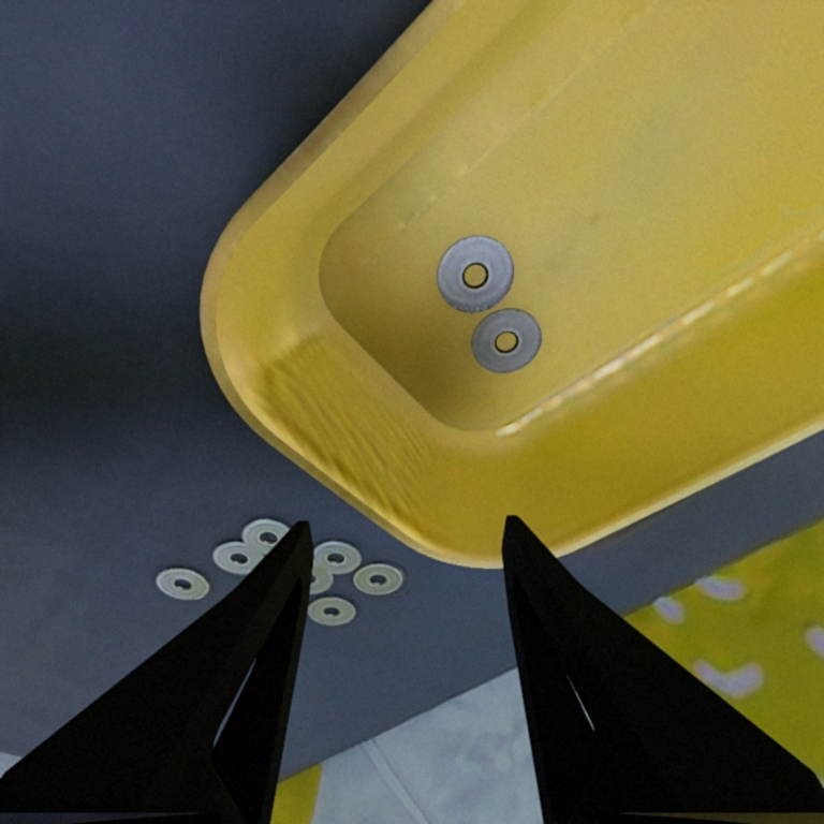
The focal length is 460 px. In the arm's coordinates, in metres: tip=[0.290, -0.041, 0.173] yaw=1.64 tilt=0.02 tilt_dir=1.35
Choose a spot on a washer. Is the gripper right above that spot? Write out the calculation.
Washer: at (168, 577)
Where the gripper would land: (404, 369)
Offset right in the picture ≈ -0.148 m
Offset up in the picture ≈ -0.145 m
Picture right, in the arm's axes = (cos(yaw), sin(yaw)) = (cos(1.64), sin(1.64)) = (-0.069, 0.998)
Picture up, in the arm's axes = (-sin(yaw), cos(yaw)) = (-0.998, -0.069)
Move = offset right × picture right + offset up × picture up = -0.148 × (-0.069, 0.998) + (-0.145) × (-0.998, -0.069) = (0.155, -0.138) m
Goal = tip + move = (0.290, -0.041) + (0.155, -0.138) = (0.445, -0.179) m
Distance to move = √(0.155² + (-0.138)²) = 0.208 m
Lined up (within 0.02 m)? 0.208 ≥ 0.02, so no
